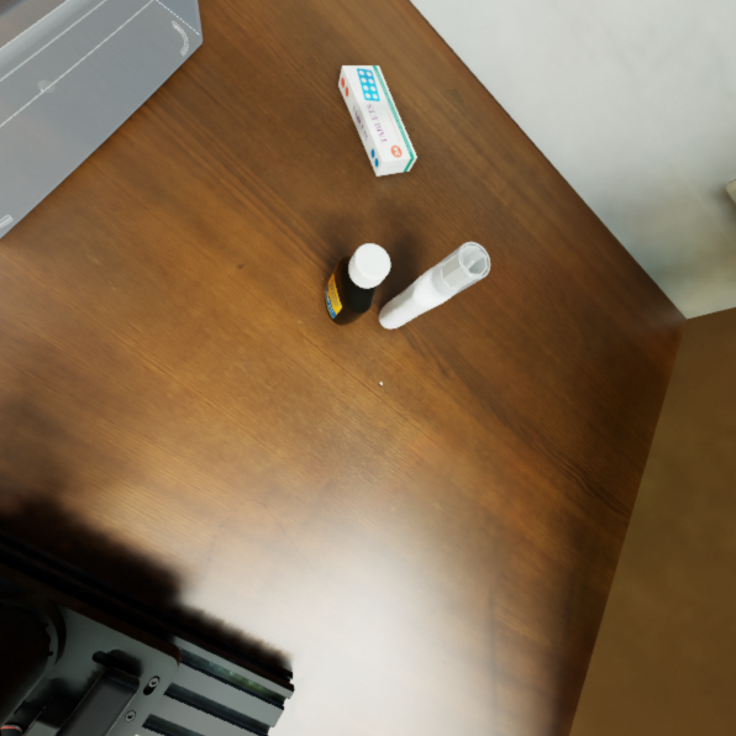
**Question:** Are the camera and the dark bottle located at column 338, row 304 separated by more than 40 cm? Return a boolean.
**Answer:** false

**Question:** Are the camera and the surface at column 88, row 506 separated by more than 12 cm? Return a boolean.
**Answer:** true

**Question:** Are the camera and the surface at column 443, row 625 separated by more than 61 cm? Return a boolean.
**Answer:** false

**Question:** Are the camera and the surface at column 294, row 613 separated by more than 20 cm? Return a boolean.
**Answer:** true

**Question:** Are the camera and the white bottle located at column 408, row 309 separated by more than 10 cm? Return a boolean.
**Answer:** true

